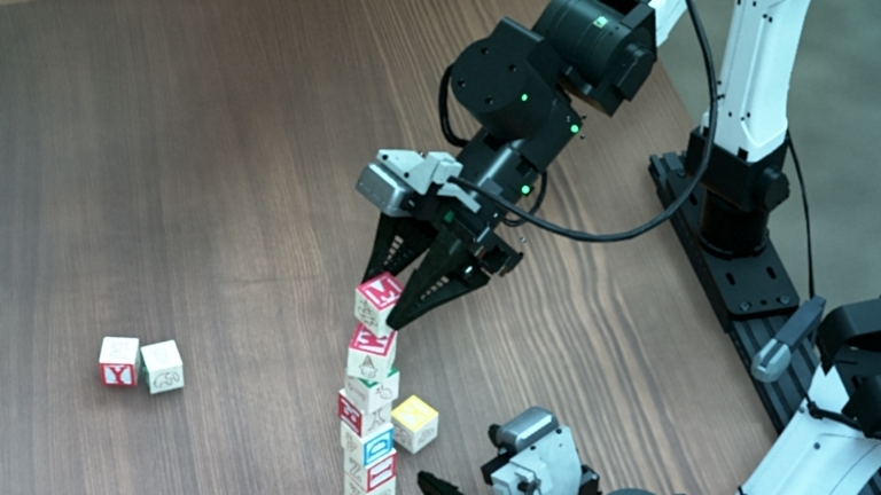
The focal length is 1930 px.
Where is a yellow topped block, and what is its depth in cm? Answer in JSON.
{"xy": [415, 435], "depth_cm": 165.1}
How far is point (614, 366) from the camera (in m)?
1.752
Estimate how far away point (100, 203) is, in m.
1.879
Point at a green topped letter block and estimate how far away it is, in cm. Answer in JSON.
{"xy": [384, 392], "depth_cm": 148.0}
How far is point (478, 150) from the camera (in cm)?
140.9
